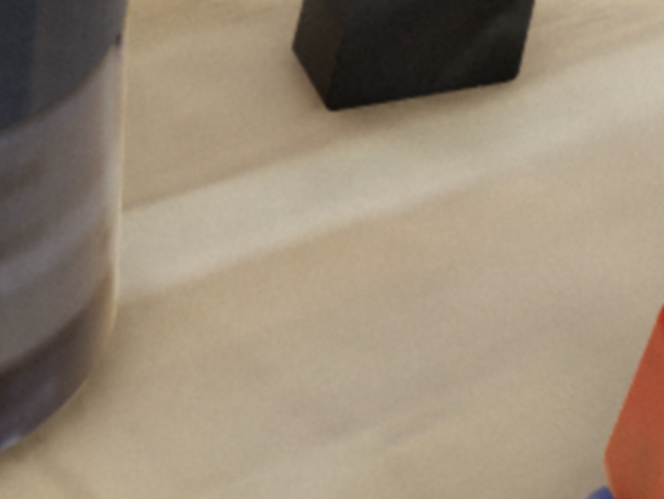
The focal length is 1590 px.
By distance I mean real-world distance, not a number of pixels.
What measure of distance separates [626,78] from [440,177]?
0.221 ft

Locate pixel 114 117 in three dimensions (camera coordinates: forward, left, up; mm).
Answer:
(283, 39, 24)

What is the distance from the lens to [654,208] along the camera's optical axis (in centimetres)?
38.8

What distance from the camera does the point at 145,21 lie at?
0.417m

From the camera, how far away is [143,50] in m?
0.408

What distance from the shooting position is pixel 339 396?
335 mm

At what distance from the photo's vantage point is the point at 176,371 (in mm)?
334

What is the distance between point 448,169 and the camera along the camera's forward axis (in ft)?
1.277

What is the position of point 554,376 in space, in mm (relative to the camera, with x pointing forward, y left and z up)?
(346, -47, -27)

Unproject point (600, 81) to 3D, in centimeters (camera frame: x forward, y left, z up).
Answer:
(42.1, -6.9, 4.4)

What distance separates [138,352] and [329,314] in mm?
44

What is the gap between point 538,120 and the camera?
16.00 inches

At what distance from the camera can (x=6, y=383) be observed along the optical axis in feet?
0.965

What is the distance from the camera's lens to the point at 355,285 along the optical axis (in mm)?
358
